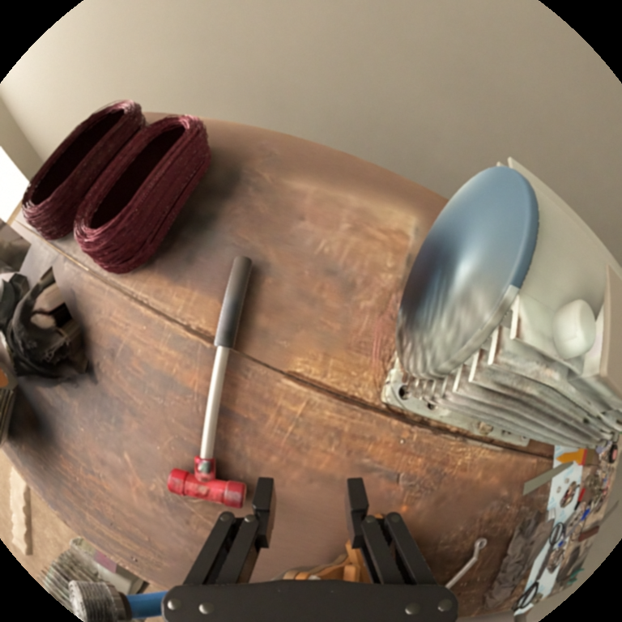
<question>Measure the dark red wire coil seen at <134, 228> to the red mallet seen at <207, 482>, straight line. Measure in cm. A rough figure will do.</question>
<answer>Measured in 3D, the distance from the dark red wire coil seen at <134, 228> to the red mallet seen at <207, 482> is 30 centimeters.</answer>
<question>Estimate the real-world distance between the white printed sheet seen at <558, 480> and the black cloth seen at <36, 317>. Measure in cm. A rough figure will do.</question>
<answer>The straight-line distance between the white printed sheet seen at <558, 480> and the black cloth seen at <36, 317> is 89 centimeters.</answer>
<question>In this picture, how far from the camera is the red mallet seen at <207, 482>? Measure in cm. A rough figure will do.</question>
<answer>From where the picture was taken, the red mallet seen at <207, 482> is about 23 centimeters away.</answer>
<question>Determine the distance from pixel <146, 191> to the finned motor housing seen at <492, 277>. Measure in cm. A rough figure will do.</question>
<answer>The Euclidean distance from pixel <146, 191> to the finned motor housing seen at <492, 277> measures 37 centimeters.</answer>
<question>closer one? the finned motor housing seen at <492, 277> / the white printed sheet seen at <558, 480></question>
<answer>Between the finned motor housing seen at <492, 277> and the white printed sheet seen at <558, 480>, the lens is nearest to the finned motor housing.</answer>
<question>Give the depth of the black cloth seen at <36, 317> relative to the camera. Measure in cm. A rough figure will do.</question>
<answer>From the viewpoint of this photo, the black cloth seen at <36, 317> is 21 centimeters away.</answer>
